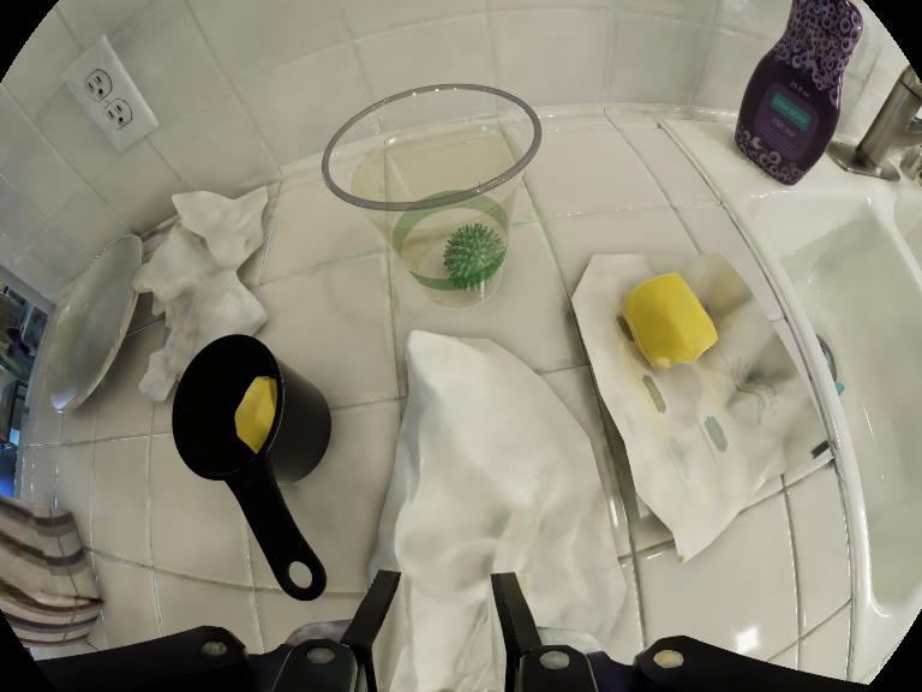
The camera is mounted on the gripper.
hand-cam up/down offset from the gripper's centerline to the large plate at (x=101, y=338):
Up 10.5 cm.
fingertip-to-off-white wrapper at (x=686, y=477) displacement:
Right 12.2 cm / up 1.3 cm / forward 7.3 cm.
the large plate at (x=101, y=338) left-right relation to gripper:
Left.
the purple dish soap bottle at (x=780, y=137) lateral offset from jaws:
Right 30.2 cm.
